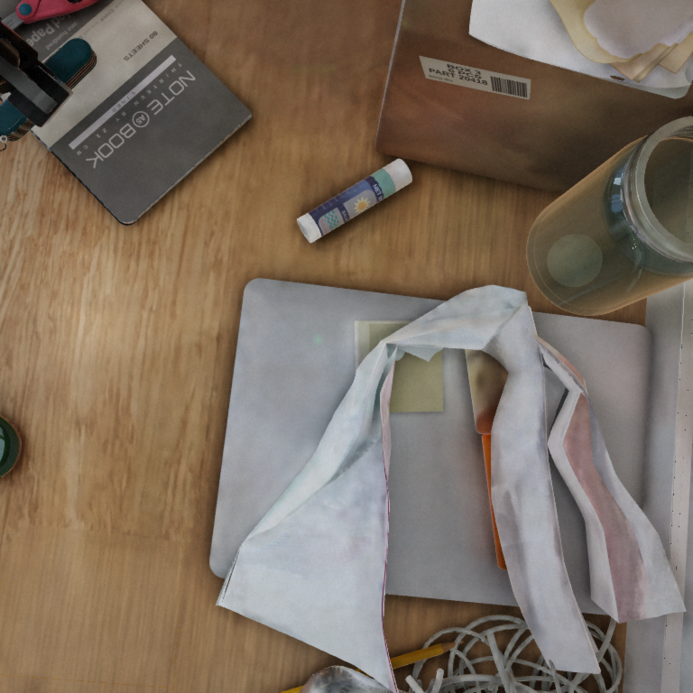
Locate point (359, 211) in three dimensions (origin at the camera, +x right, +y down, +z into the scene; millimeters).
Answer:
(10, -103, 532)

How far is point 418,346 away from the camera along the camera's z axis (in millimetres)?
518

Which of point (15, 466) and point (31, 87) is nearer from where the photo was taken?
point (31, 87)

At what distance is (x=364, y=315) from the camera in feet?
1.71

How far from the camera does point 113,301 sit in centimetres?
52.5

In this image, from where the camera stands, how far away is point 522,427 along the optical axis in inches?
18.40

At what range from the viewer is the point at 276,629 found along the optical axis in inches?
19.21

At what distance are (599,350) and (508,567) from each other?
180 millimetres

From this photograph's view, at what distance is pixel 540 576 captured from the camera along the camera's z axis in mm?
452

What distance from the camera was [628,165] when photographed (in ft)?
1.32

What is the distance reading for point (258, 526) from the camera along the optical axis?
492 millimetres

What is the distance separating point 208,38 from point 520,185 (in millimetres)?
274

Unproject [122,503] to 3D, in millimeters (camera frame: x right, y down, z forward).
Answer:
(-164, 115, 510)

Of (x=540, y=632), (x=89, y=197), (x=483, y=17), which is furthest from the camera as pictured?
(x=89, y=197)

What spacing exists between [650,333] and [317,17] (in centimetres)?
36.5

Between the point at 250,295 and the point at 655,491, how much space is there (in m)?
0.33

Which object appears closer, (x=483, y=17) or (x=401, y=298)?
(x=483, y=17)
